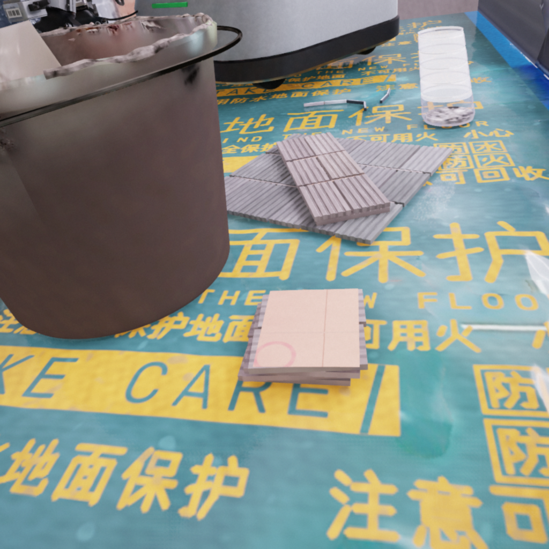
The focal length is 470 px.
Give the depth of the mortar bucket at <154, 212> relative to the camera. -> About 426mm.
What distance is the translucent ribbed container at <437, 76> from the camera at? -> About 777mm.
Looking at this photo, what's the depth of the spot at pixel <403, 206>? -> About 612mm.
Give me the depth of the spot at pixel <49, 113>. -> About 348mm.
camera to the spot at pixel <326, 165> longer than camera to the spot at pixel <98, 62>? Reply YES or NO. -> YES.
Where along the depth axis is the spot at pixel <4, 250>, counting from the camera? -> About 414mm.
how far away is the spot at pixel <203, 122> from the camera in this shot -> About 447mm.
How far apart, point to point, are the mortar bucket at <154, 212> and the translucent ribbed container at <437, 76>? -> About 581mm.
